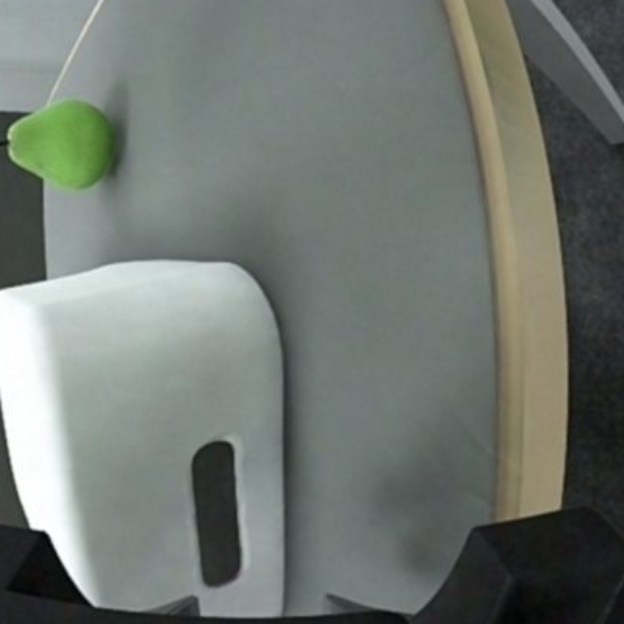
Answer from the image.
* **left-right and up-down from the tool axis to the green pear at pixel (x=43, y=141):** Left by 6.0 inches and up by 6.8 inches.
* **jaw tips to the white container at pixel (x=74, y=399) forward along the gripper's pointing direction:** 1.2 inches.
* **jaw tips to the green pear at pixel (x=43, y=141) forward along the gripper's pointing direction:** 8.1 inches.
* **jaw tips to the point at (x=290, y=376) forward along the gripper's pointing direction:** 2.7 inches.
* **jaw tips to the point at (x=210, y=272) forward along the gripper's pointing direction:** 3.7 inches.
